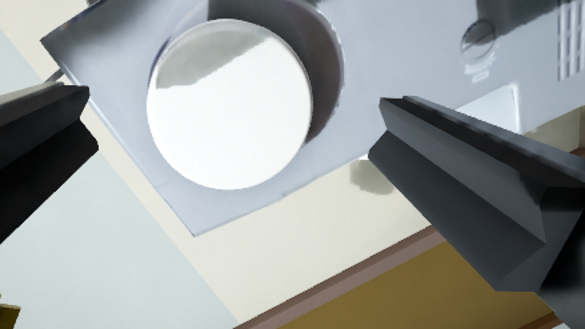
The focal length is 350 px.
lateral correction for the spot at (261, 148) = right
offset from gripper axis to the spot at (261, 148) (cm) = right: 1.1, then down: 2.1
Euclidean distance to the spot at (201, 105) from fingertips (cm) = 2.1
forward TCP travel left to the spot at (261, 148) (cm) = 1.9
